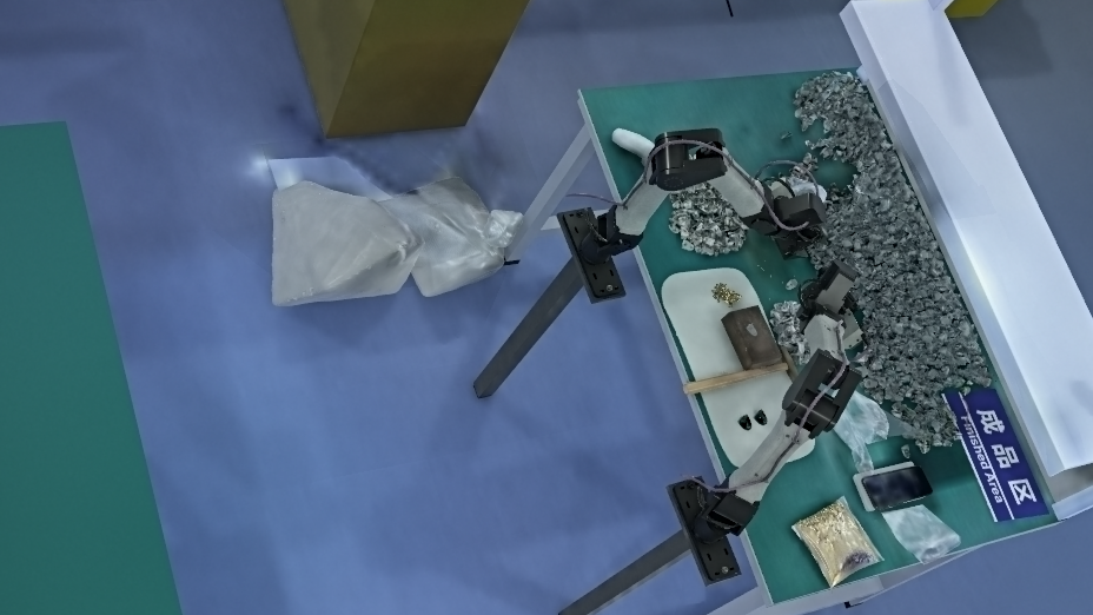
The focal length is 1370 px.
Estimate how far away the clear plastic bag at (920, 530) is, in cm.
267.6
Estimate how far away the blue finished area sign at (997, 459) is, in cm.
299.0
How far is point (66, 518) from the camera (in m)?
2.282
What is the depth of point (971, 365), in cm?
308.9
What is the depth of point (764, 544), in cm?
271.9
